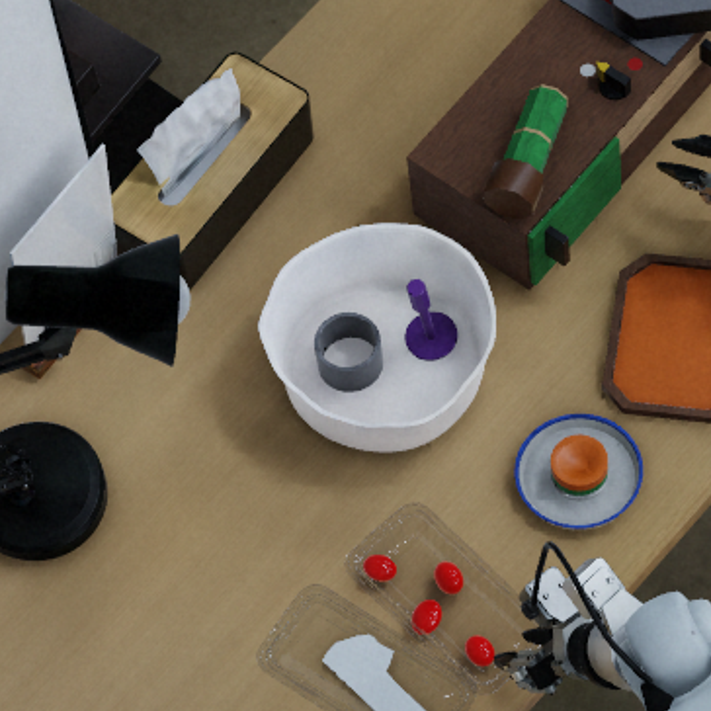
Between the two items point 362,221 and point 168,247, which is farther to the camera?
point 362,221

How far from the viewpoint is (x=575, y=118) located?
406.7 cm

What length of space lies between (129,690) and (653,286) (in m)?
0.668

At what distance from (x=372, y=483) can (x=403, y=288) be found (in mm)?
219

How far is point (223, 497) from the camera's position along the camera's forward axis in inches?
158.28

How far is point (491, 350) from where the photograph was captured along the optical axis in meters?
4.076

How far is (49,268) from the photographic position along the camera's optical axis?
368.0 centimetres

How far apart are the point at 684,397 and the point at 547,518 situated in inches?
7.55

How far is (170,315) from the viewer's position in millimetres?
3650

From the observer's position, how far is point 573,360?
4064 millimetres

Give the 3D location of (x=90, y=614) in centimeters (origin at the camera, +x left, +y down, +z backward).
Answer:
(25.8, 25.2, -397.0)

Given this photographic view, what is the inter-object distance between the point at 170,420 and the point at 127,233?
0.193 metres

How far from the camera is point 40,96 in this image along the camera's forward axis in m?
3.890

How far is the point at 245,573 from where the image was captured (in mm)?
3979

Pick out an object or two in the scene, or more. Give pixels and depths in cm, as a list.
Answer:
- tissue box (241,151): 411.7 cm
- plate (532,473): 400.3 cm
- white round bowl (377,282): 411.0 cm
- black desk lamp (16,504): 399.3 cm
- ring (348,327): 406.8 cm

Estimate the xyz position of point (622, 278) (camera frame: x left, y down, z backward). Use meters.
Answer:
(-0.267, -0.077, -4.090)

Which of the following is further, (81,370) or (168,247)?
(81,370)

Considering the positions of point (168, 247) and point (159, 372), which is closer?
point (168, 247)
